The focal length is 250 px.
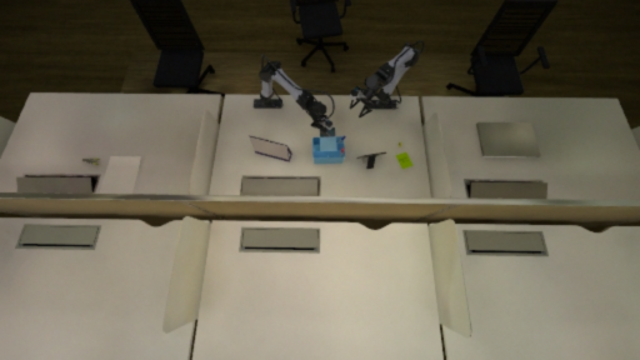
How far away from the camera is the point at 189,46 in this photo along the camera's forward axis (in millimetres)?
2464

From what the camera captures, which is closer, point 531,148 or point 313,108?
point 313,108

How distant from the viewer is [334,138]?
1549 millimetres

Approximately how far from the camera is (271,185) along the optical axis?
4.987ft

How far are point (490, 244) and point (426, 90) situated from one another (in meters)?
2.000

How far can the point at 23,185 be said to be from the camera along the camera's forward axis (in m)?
1.533

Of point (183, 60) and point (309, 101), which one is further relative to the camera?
point (183, 60)

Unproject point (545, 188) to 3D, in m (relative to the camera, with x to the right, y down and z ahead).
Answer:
(1.380, 0.050, 1.506)

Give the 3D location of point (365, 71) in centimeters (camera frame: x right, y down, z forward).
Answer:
(55.2, -130.9, 298.1)

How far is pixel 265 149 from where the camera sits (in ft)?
5.021

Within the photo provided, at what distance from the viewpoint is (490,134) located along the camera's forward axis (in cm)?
162.8

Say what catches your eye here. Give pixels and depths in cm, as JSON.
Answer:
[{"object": "blue desk organizer", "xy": [324, 155], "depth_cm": 157.4}, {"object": "desk calendar", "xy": [279, 150], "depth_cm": 149.7}, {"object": "chair", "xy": [324, 24], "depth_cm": 260.4}, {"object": "laptop", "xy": [516, 136], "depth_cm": 162.1}]

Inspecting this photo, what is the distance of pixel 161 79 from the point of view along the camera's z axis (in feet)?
7.855

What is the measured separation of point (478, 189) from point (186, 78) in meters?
2.650

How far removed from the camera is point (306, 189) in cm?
152.0

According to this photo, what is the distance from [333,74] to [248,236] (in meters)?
2.250

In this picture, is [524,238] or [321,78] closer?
[524,238]

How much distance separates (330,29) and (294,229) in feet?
7.110
